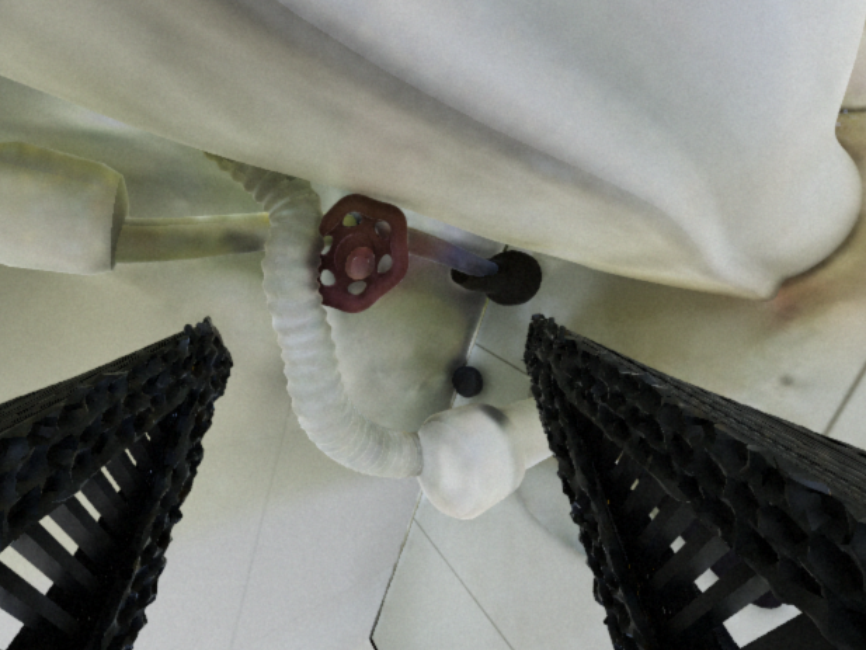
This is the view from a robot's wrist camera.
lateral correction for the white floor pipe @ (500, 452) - Right
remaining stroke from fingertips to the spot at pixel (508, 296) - 27 cm
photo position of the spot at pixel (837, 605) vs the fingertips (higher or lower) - Lower
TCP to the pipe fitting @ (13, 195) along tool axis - 5 cm
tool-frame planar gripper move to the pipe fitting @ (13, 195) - 13 cm left; 2 cm up
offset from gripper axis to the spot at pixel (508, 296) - 15 cm right; 16 cm down
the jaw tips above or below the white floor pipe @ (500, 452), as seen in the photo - Above
